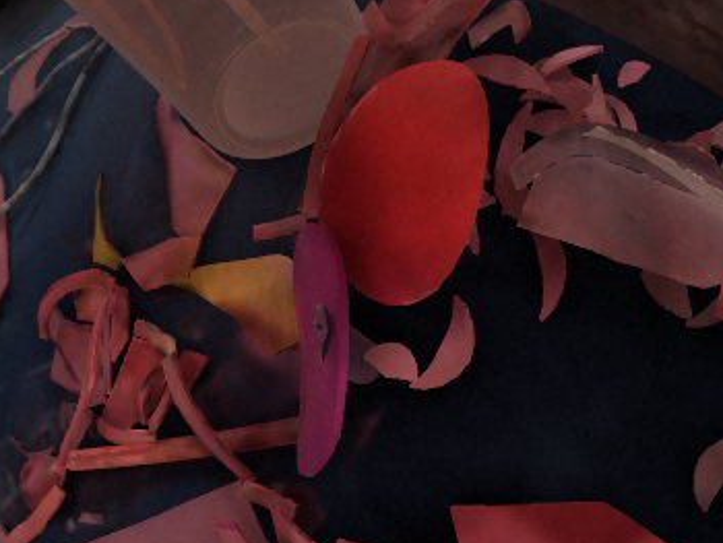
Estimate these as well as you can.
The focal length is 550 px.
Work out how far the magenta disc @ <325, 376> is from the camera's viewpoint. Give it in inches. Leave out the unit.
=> 5.2
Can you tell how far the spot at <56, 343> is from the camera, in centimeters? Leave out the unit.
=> 20.9
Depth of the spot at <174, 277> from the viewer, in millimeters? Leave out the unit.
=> 198
